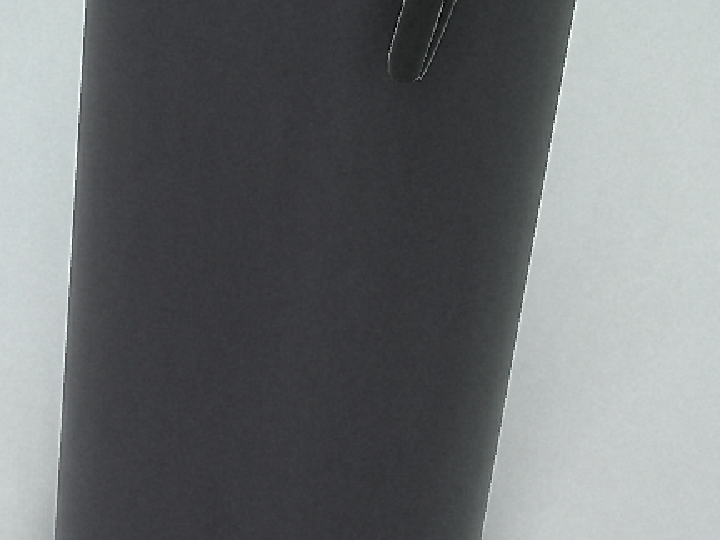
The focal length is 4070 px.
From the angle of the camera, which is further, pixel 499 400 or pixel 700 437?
pixel 700 437

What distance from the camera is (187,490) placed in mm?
607

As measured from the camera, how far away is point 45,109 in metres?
0.749

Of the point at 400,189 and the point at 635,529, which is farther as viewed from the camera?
the point at 635,529

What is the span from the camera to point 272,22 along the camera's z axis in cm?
53.5

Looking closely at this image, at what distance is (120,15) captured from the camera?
55.5cm

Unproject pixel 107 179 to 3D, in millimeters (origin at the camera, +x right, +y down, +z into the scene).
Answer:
(-36, -13, 578)

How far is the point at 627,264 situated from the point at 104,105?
0.186m

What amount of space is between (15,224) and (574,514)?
115 mm

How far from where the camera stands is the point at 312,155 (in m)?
0.551

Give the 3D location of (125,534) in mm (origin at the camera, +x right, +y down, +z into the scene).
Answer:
(-36, 40, 623)

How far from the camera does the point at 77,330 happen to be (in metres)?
0.611

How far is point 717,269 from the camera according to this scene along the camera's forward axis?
736mm

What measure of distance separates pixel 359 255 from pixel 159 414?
0.164 ft

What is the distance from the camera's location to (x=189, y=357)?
1.924 feet

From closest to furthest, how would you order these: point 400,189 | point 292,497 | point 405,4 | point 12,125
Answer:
point 405,4
point 400,189
point 292,497
point 12,125

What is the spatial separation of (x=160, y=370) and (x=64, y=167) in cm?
15.3

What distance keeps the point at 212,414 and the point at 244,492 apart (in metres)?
0.016

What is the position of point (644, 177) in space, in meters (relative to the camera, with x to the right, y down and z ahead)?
(0.052, -0.017, 0.751)

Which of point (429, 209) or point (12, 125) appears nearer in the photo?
point (429, 209)

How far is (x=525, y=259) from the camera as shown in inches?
23.54

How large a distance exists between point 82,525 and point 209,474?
0.040 metres

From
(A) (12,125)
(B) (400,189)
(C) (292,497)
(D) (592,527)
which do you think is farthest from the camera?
(A) (12,125)
